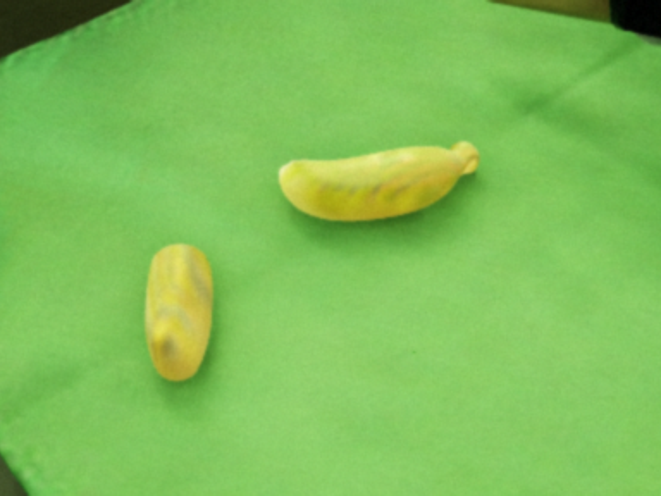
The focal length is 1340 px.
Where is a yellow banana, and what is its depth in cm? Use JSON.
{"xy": [398, 186], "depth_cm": 41.5}
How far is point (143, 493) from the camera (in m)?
0.360
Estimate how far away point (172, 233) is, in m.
0.422
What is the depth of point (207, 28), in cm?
49.7
